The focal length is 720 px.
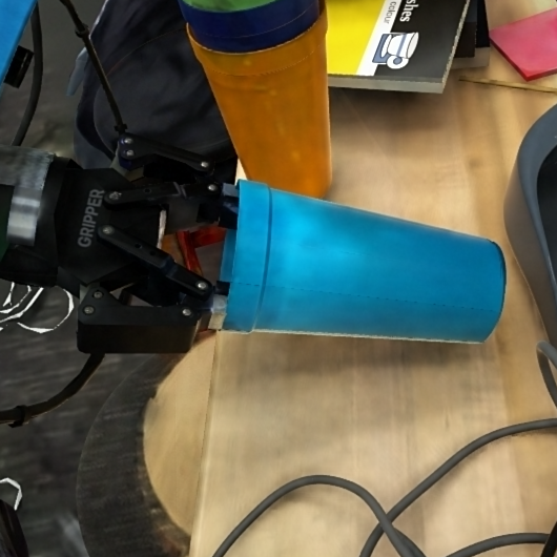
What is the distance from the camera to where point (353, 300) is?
38.1 cm

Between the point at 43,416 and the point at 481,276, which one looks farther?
the point at 43,416

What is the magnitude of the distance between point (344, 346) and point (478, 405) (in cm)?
9.1

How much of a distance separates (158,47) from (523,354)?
78.3cm

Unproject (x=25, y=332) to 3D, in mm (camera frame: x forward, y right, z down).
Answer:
(1778, -624, 134)

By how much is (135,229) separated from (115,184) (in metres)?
0.035

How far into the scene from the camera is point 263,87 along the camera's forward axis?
0.447 metres

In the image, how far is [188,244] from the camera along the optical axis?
4.495 feet

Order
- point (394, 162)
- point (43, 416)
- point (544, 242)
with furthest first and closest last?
1. point (43, 416)
2. point (394, 162)
3. point (544, 242)

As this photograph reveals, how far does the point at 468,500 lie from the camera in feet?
1.303

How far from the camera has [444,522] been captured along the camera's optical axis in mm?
392

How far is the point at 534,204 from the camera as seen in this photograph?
436mm

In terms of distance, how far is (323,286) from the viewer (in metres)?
0.376

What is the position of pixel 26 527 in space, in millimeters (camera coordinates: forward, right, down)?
(1471, -514, 507)

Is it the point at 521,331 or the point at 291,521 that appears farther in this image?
the point at 521,331

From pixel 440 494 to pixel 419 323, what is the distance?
0.314ft

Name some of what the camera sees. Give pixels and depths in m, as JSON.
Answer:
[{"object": "black cable", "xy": [550, 554], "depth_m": 0.332}, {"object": "tangled dark grey cable", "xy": [405, 545], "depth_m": 0.325}, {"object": "blue cup", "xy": [297, 276], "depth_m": 0.373}, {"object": "navy cup", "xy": [271, 27], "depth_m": 0.414}]

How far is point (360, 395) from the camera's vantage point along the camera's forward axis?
0.447m
